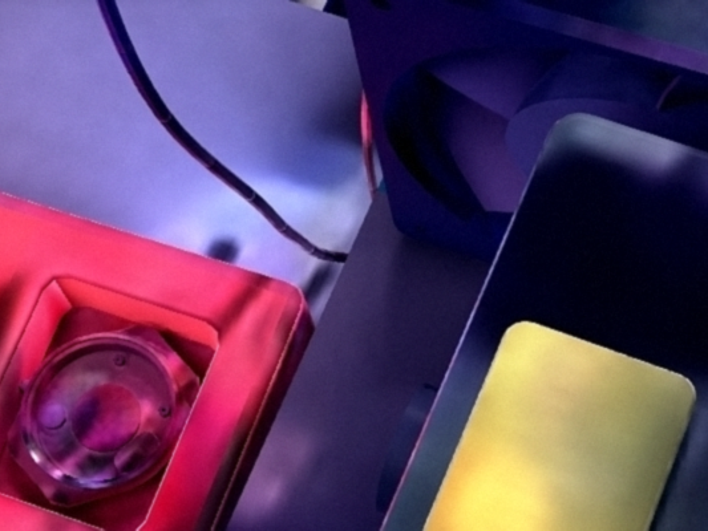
The estimated distance from the clear round disc at (94, 388) to the dark cord at (120, 43) is 0.19 meters.
The z-distance from the camera to the clear round disc at (94, 388) is 0.53 meters.
The camera sees point (393, 361) at a depth of 0.44 meters.
Measured from the camera, the dark cord at (120, 43) is 0.36 meters away.
Given point (302, 316) and point (448, 519), the farther one from the lens is point (302, 316).
From where the picture was taken, point (683, 502) is about 0.30 meters away.
